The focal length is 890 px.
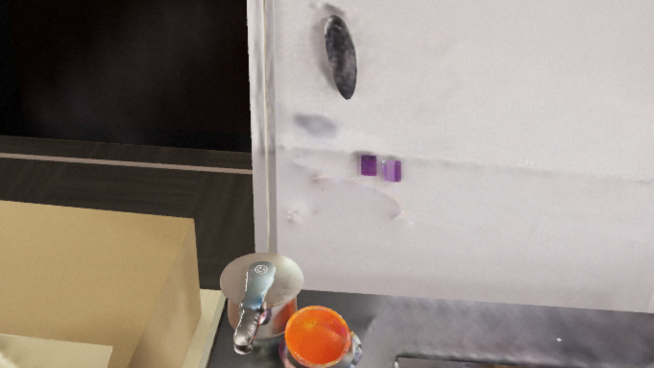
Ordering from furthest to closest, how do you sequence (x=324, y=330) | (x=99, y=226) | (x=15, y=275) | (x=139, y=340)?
(x=99, y=226) > (x=15, y=275) > (x=139, y=340) > (x=324, y=330)

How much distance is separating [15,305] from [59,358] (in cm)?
29.8

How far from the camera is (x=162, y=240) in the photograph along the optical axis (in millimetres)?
2093

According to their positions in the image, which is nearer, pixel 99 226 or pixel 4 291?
pixel 4 291

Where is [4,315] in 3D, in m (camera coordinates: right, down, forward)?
(-0.665, 0.271, 1.881)

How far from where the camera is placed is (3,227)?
212.6cm

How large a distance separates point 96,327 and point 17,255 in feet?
1.05

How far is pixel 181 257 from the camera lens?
208.8 cm

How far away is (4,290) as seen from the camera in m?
1.95

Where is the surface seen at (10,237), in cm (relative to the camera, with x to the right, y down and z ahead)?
(-72.9, 12.3, 209.4)

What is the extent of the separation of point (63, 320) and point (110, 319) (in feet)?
0.31

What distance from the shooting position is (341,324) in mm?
1472

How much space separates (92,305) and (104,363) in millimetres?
277

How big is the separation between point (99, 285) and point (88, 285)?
0.074ft

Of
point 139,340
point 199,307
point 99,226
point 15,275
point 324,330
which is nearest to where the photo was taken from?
point 324,330

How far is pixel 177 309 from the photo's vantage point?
6.859 feet

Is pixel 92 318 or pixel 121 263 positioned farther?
pixel 121 263

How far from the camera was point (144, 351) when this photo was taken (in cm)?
186.6

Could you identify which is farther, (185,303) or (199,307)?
(199,307)

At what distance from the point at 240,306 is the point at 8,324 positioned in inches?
26.01

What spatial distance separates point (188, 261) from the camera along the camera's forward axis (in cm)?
215.3

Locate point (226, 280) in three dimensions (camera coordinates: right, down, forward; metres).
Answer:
(-0.168, 0.160, 1.509)

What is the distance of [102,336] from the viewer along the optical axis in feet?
6.01
